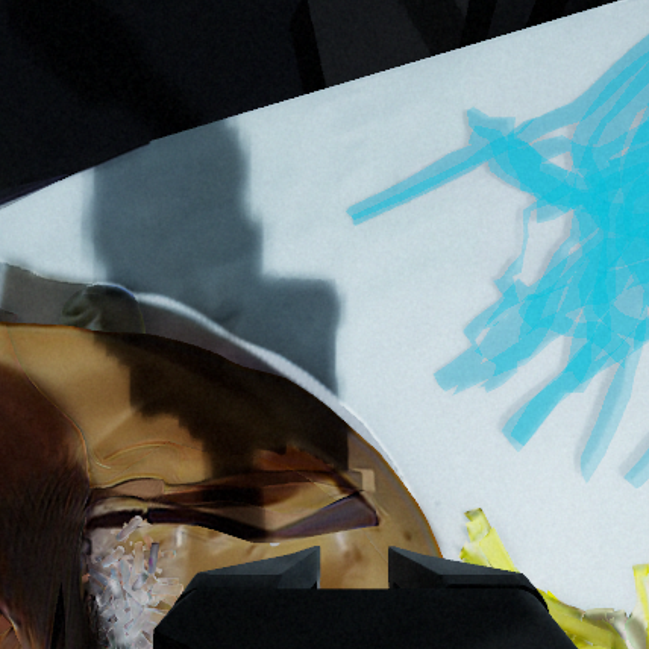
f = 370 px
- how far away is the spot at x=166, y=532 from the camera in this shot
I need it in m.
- 0.224 m
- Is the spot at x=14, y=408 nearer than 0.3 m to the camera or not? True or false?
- true
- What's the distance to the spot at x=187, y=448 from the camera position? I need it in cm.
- 21.4 cm
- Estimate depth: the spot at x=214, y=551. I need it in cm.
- 21.9 cm
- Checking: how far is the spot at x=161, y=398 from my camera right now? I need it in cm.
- 20.5 cm
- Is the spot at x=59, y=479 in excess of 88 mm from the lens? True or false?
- true
